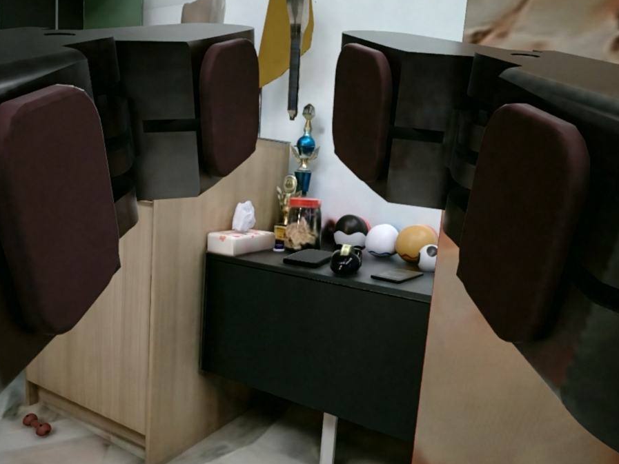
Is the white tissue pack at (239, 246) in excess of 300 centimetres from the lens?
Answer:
no
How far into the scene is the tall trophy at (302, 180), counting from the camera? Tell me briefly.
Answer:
About 162.5 centimetres.
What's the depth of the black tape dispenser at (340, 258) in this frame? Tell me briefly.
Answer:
119.1 centimetres.
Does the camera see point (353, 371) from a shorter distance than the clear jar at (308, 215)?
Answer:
yes
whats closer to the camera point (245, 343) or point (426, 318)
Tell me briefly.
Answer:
Point (426, 318), it seems.
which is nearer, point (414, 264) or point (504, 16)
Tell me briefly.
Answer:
That's point (504, 16).
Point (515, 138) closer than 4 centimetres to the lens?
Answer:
no
